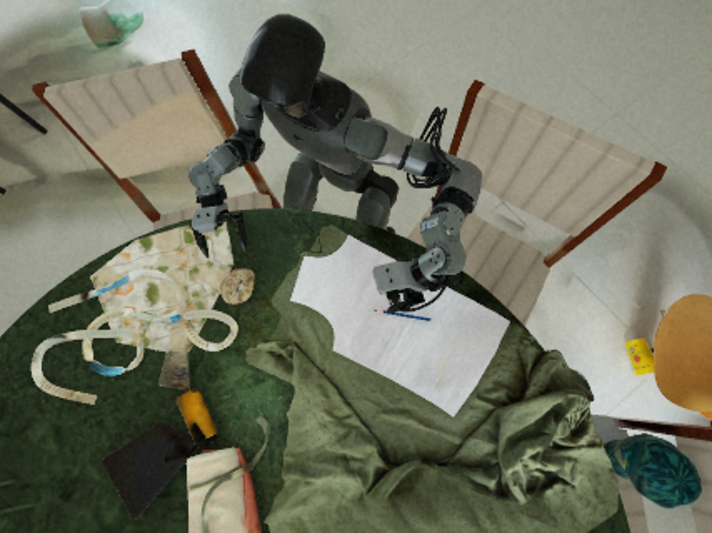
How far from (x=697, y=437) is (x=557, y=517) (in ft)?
1.218

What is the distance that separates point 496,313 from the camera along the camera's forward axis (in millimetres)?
941

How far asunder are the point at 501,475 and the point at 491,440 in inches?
2.61

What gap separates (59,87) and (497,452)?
1.300 meters

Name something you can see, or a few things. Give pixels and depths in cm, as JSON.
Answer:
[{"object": "olive green fabric", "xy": [546, 448], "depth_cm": 83.0}, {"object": "cream folded fabric", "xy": [224, 460], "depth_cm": 85.3}, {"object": "small yellow container", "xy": [642, 365], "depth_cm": 156.2}, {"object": "dining chair", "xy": [147, 125], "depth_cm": 109.7}]

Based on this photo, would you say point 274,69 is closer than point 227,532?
Yes

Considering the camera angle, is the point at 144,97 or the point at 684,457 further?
the point at 144,97

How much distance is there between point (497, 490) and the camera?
0.835 metres

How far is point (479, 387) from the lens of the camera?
2.954ft

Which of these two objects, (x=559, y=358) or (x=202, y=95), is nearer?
(x=559, y=358)

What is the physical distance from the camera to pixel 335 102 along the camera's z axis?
30.22 inches

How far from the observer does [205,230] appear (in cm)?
86.1

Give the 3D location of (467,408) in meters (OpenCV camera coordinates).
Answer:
(0.241, 0.307, 0.889)

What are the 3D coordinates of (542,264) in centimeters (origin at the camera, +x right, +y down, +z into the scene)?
(58.8, -0.8, 130.0)

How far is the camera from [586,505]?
2.659 ft

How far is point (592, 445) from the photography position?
2.766 feet

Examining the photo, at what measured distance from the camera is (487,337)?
92.7cm

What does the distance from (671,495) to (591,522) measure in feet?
0.689
